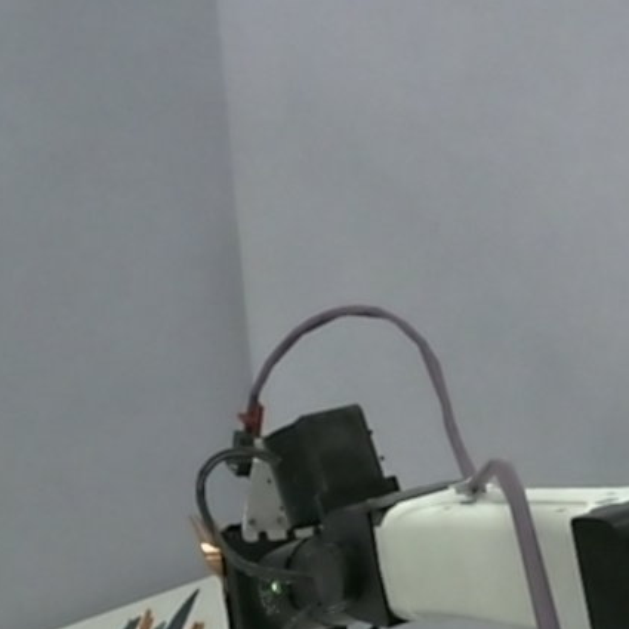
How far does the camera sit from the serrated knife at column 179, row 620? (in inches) About 37.9in from the camera.
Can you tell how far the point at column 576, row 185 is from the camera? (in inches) I'd estimate 31.0in.
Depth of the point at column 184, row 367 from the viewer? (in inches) Depth: 47.1in.
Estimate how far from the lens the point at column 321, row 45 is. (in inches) 40.3in.
